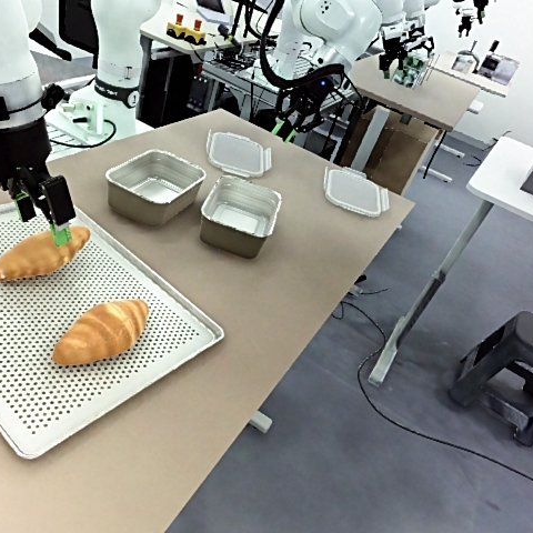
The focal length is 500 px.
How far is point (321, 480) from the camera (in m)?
1.596
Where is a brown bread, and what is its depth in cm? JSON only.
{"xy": [48, 255], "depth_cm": 67.9}
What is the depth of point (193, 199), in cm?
97.3
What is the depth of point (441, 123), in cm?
202.6
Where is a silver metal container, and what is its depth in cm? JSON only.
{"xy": [148, 190], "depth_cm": 97.1}
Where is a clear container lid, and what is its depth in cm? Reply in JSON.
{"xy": [232, 148], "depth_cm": 122.2}
